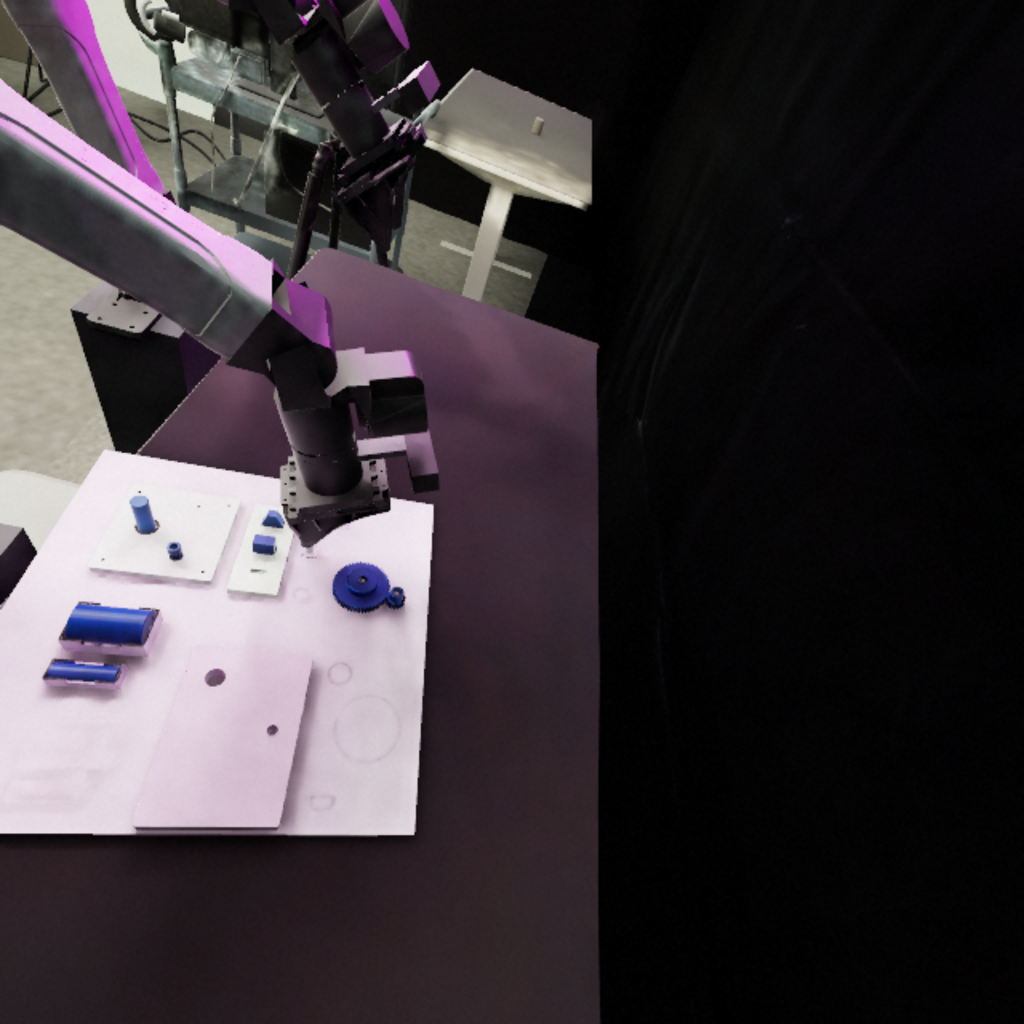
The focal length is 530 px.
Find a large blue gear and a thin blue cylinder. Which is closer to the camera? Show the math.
Large blue gear: pixel (365, 594), depth ≈ 58.4 cm
Thin blue cylinder: pixel (56, 671), depth ≈ 45.1 cm
Depths: 45.1 < 58.4
Closer to the camera: thin blue cylinder
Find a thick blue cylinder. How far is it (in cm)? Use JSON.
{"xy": [112, 632], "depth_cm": 47.1}
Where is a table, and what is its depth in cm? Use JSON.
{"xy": [557, 172], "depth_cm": 183.7}
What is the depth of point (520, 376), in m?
0.989
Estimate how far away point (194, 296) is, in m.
0.336
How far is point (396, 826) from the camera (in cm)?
46.9
